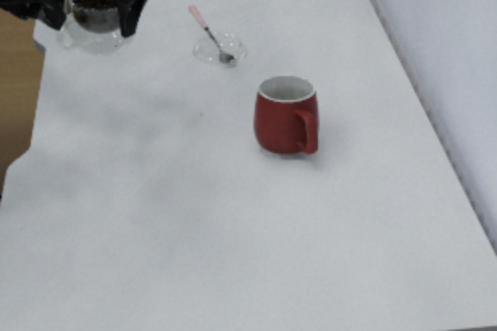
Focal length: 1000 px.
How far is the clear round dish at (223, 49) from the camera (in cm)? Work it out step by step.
Real size ≈ 8.7 cm
Opposite edges: (193, 49), (246, 49)
Size in pixels = 246 - 193 = 53 px
Distance from the camera = focal length * real size / size in pixels = 1000 * 8.7 / 53 = 164.2 cm
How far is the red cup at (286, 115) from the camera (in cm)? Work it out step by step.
Real size ≈ 11.9 cm
Opposite edges: (286, 74), (286, 154)
Size in pixels = 154 - 74 = 80 px
Distance from the camera = focal length * real size / size in pixels = 1000 * 11.9 / 80 = 148.8 cm
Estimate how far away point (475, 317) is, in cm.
114.4
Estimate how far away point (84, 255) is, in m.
1.195
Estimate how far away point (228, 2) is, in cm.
186.2
